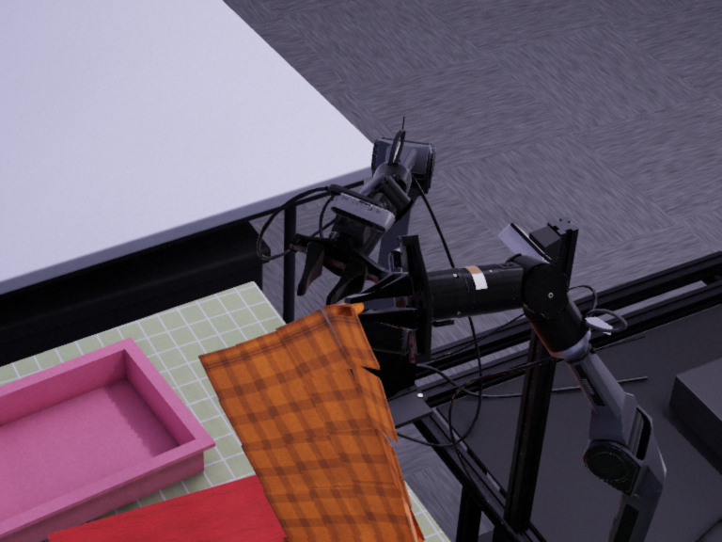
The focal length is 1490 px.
Please tell me the depth of the spot at (92,346) as seen from the camera. In m, please. Digits only.
=> 2.55
Which is the more distant of the spot at (65,438) and the spot at (324,412)?
=> spot at (65,438)
If I'm looking through this camera, how far away is the spot at (569,426) (m)? Digits only.
=> 2.50
The spot at (63,60) to the spot at (11,424), how far (m)? Digits only.
=> 1.16
